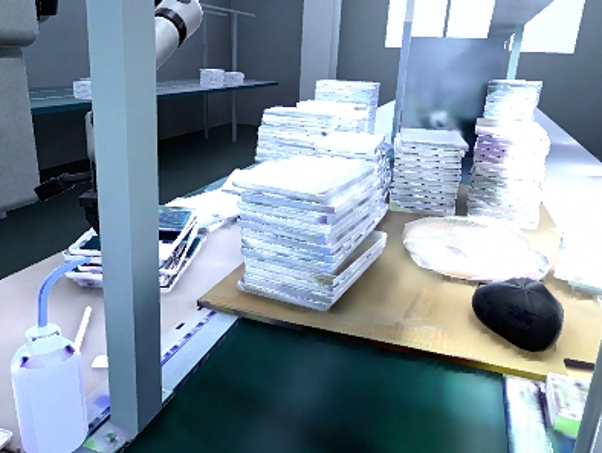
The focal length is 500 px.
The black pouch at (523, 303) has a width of 124 millimetres.
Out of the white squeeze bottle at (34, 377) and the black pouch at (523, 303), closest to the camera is the white squeeze bottle.
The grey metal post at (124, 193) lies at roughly 430 millimetres from the camera.
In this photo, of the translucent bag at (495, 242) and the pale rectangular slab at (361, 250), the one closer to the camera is the pale rectangular slab.
